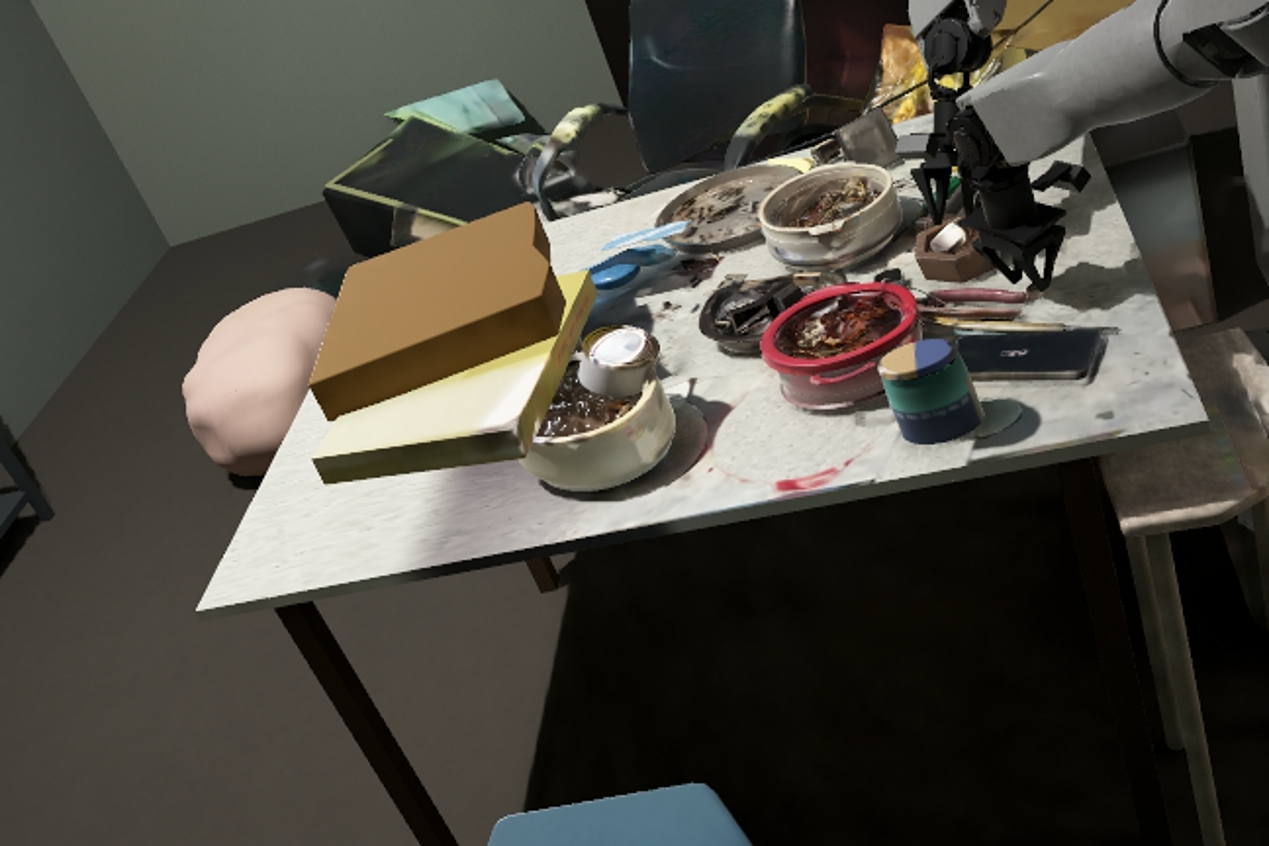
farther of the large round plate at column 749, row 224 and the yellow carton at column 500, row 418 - The large round plate
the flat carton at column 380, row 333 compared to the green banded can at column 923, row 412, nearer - The green banded can
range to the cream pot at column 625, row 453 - 1.65 meters
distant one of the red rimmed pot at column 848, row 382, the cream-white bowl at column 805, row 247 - The cream-white bowl
